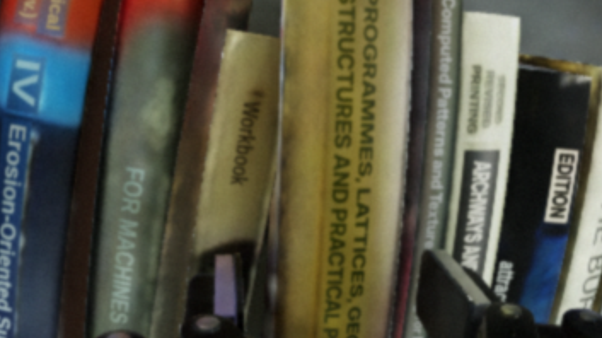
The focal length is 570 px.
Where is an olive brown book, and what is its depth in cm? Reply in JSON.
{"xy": [318, 171], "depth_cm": 12.7}
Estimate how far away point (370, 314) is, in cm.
13.6
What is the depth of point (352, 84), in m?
0.121
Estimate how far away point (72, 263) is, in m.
0.217
